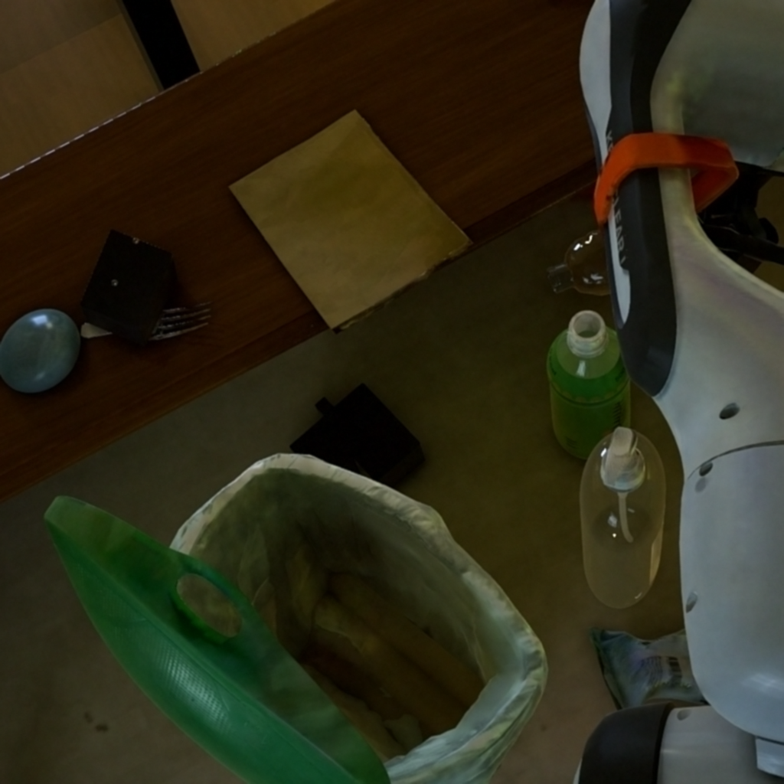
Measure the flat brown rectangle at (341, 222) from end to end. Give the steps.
True span ~ 13.5 cm
Edges: (283, 264), (410, 173)
Apparent span = sqrt((410 - 283)**2 + (264 - 173)**2) = 156 px
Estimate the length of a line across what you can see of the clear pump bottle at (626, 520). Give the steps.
True span ~ 6.5 cm
Edges: (581, 519), (663, 521)
Apparent span = sqrt((663 - 581)**2 + (521 - 519)**2) = 82 px
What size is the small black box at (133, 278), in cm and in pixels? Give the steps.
True span ~ 8.1 cm
Edges: (111, 332), (148, 243)
Apparent span = sqrt((148 - 111)**2 + (332 - 243)**2) = 96 px
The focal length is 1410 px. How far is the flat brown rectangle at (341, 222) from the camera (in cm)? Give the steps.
Distance from the camera = focal length * true span / apparent span = 1410 * 13.5 / 156 = 122.0 cm
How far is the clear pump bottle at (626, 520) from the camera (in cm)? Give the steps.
Distance from the camera = focal length * true span / apparent span = 1410 * 6.5 / 82 = 111.8 cm
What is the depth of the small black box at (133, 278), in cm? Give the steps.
Distance from the camera = focal length * true span / apparent span = 1410 * 8.1 / 96 = 119.0 cm
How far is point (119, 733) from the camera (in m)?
1.205
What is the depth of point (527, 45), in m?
1.245
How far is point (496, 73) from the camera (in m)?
1.237
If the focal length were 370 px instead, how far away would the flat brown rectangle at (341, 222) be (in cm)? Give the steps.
Distance from the camera = focal length * true span / apparent span = 370 * 13.5 / 156 = 32.0 cm
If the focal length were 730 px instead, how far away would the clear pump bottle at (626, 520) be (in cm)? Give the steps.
Distance from the camera = focal length * true span / apparent span = 730 * 6.5 / 82 = 57.9 cm
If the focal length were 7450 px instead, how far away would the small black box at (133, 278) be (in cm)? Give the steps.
Distance from the camera = focal length * true span / apparent span = 7450 * 8.1 / 96 = 628.6 cm
